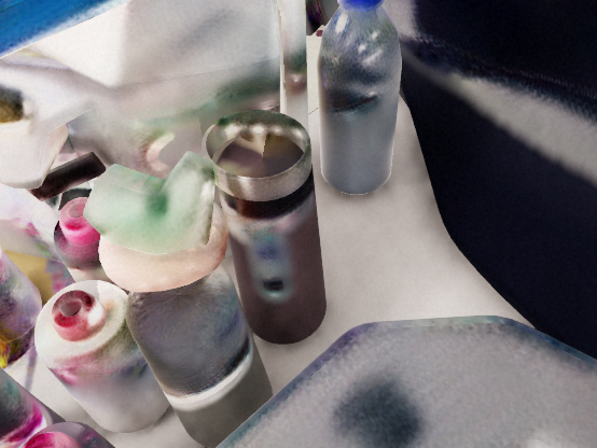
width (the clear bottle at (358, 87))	6 cm
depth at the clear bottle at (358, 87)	41 cm
